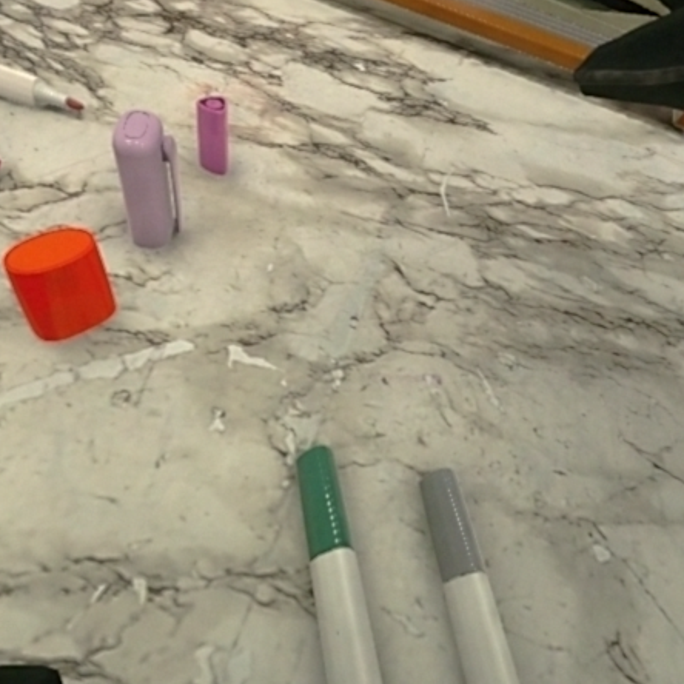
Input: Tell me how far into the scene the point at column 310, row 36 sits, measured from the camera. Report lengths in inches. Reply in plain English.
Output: The point at column 310, row 36 lies at roughly 13 inches from the camera.
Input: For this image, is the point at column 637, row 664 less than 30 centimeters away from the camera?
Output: Yes.
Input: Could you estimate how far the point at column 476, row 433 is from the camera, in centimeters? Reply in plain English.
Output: Along the camera's viewing axis, the point at column 476, row 433 is 18 centimeters out.
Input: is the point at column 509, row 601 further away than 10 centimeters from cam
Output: Yes.
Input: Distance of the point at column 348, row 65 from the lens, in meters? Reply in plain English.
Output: The distance between the lens and the point at column 348, row 65 is 0.33 meters.
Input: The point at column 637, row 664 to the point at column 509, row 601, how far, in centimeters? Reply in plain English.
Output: The distance of the point at column 637, row 664 from the point at column 509, row 601 is about 4 centimeters.
